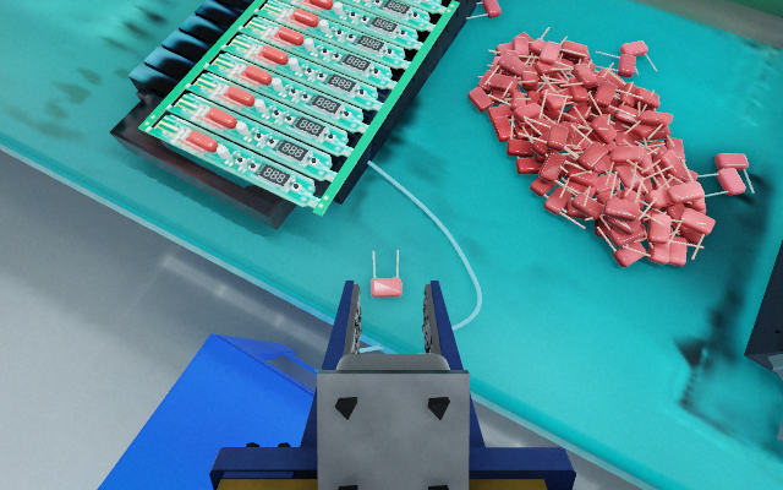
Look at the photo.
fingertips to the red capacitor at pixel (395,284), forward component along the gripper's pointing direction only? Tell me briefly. Roughly 0.034 metres.
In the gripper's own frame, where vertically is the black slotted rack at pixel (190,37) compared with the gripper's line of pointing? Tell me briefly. About 0.106 metres up.
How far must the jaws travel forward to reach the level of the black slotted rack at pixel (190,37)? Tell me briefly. Roughly 0.132 metres ahead of the tips.
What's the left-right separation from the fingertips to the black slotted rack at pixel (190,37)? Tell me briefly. Something like 0.123 metres left.
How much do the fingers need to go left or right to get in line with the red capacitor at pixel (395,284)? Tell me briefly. 0.002 metres right, roughly.
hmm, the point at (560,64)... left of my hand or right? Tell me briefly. Right.
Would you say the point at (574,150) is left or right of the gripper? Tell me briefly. Pretty sure it's right.
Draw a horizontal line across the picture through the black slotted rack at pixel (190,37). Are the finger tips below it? Yes.
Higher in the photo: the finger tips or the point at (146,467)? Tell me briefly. In the photo, the finger tips appear higher than the point at (146,467).
